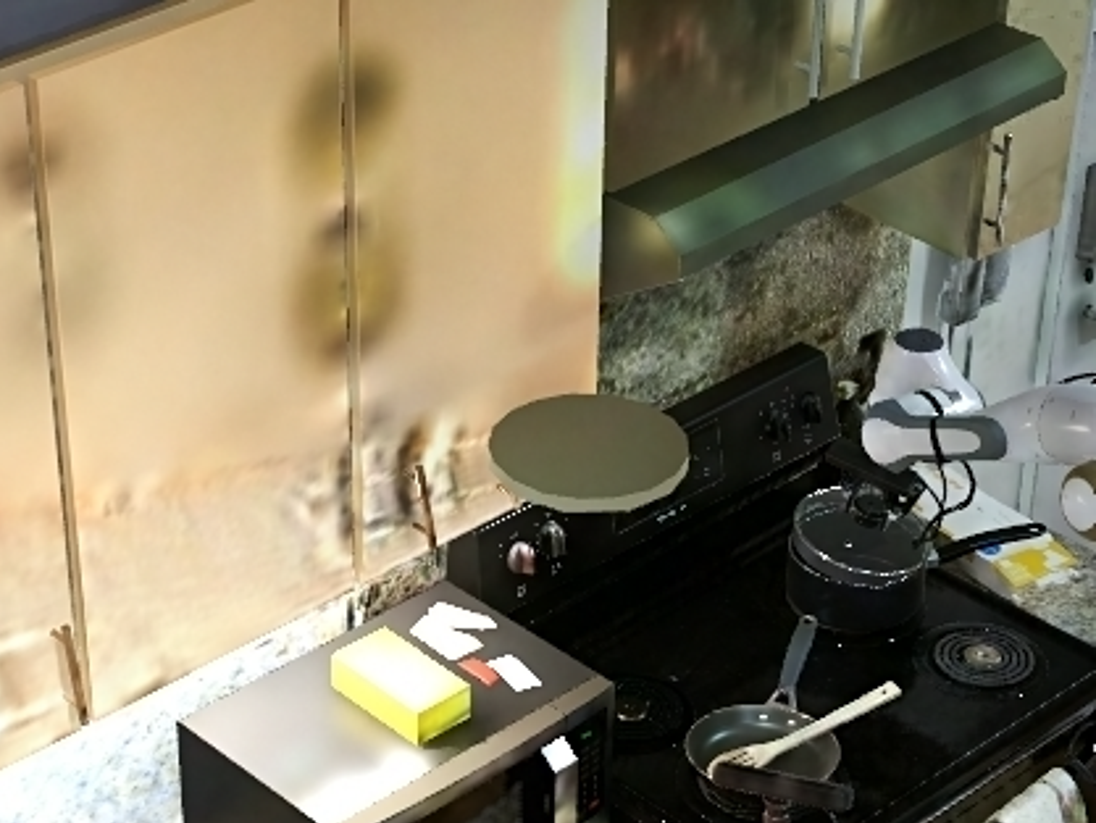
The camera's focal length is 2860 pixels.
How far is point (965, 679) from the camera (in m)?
4.16
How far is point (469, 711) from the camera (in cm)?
375.9
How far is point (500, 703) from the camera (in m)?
3.79
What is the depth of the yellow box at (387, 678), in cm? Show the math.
Actual size ≈ 18.2 cm
Endpoints: (344, 649), (456, 724)
Apparent size = sqrt((456 - 344)^2 + (724 - 649)^2) = 135 px
Distance = focal length * actual size / apparent size = 2860 * 18.2 / 135 = 385.6 cm
